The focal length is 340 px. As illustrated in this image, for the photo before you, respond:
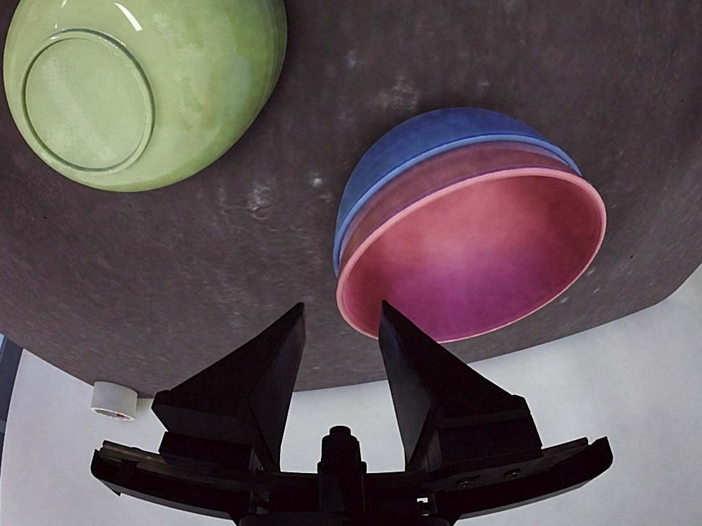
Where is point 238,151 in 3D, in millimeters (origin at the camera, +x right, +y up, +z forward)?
(-69, 69, 191)

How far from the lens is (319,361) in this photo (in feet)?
1.58

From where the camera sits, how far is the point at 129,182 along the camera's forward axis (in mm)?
118

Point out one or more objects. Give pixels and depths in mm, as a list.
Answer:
- green bowl (167,91): 90 mm
- blue bowl (438,131): 127 mm
- orange-pink bowl (442,264): 236 mm

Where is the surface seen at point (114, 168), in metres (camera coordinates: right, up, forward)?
(-0.092, 0.037, 0.105)

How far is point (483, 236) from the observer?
22.5 cm

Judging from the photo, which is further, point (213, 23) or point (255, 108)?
point (255, 108)

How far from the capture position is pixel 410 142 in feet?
0.43

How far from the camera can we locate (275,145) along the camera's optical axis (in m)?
0.19

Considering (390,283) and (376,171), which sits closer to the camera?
(376,171)

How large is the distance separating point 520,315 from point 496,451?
6.20 inches

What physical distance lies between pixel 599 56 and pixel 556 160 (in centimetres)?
12.5

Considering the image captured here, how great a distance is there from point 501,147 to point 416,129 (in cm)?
3.9

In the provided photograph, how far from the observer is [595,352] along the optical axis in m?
0.55

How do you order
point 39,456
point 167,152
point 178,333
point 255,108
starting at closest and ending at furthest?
point 167,152 < point 255,108 < point 178,333 < point 39,456

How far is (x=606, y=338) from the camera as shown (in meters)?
0.56

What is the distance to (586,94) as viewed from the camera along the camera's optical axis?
0.17m
